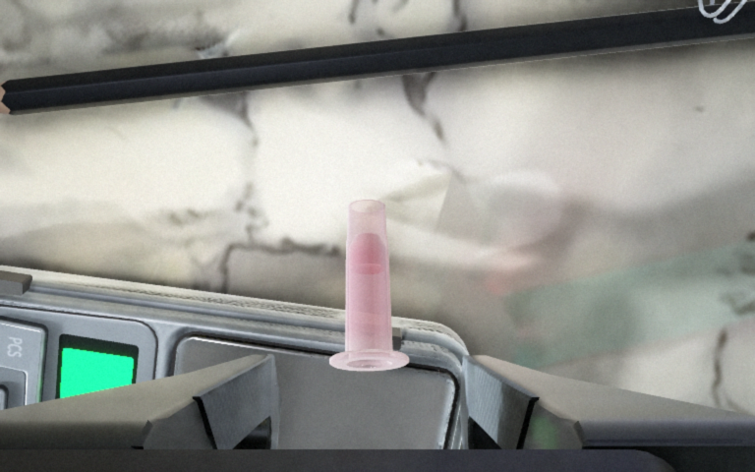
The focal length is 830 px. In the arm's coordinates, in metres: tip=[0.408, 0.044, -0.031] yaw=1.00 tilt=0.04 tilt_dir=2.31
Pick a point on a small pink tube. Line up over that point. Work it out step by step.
Small pink tube: pixel (369, 237)
Where the gripper would land: (370, 369)
Error right in the image ≈ 0.000 m
Error up in the image ≈ 0.026 m
Image right, in the arm's axes = (cos(yaw), sin(yaw)) = (cos(1.00), sin(1.00)) = (0.540, 0.841)
Image up, in the arm's axes = (-sin(yaw), cos(yaw)) = (-0.841, 0.540)
Move = error right × image right + error up × image up = 0.000 × (0.540, 0.841) + 0.026 × (-0.841, 0.540) = (-0.022, 0.014) m
New position = tip + move = (0.408, 0.044) + (-0.022, 0.014) = (0.386, 0.058) m
Length of the move = √((-0.022)² + 0.014²) = 0.026 m
Lined up before moving (within 0.02 m)? 0.026 ≥ 0.02, so no
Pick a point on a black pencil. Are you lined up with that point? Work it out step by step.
Black pencil: pixel (619, 32)
Where the gripper would land: (370, 369)
Error right in the image ≈ 0.047 m
Error up in the image ≈ 0.065 m
Image right, in the arm's axes = (cos(yaw), sin(yaw)) = (cos(1.00), sin(1.00)) = (0.540, 0.841)
Image up, in the arm's axes = (-sin(yaw), cos(yaw)) = (-0.841, 0.540)
Move = error right × image right + error up × image up = 0.047 × (0.540, 0.841) + 0.065 × (-0.841, 0.540) = (-0.029, 0.075) m
New position = tip + move = (0.408, 0.044) + (-0.029, 0.075) = (0.379, 0.119) m
Length of the move = √((-0.029)² + 0.075²) = 0.080 m
Lined up (within 0.02 m)? 0.080 ≥ 0.02, so no
